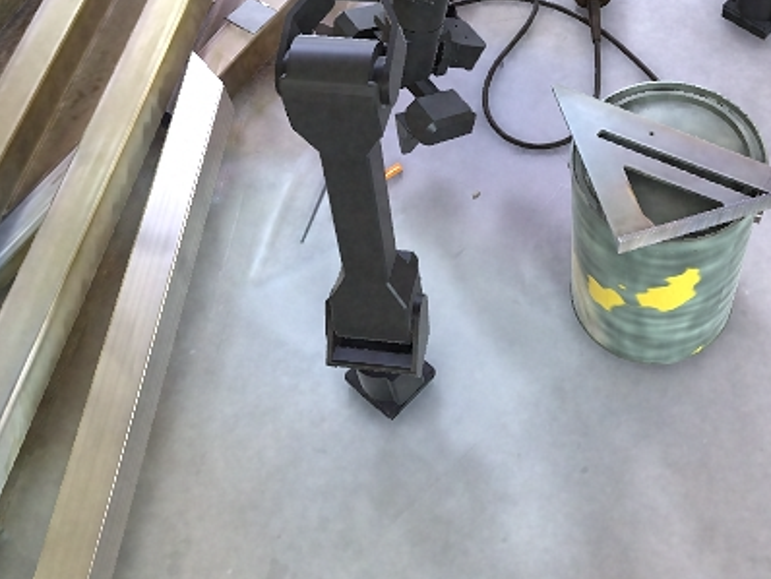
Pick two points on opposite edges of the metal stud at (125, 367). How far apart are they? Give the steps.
True size ≈ 6.1 cm
Edges: (98, 359), (164, 379)
Apparent size = √((164 - 98)² + (379 - 359)²) = 69 px
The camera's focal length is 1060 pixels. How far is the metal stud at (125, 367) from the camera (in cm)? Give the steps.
Distance from the camera = focal length · true size / apparent size = 1060 · 6.1 / 69 = 93.7 cm
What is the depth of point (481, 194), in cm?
115.4
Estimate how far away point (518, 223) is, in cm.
113.1
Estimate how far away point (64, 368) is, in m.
1.063
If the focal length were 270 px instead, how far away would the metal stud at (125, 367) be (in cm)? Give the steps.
Distance from the camera = focal length · true size / apparent size = 270 · 6.1 / 69 = 23.9 cm
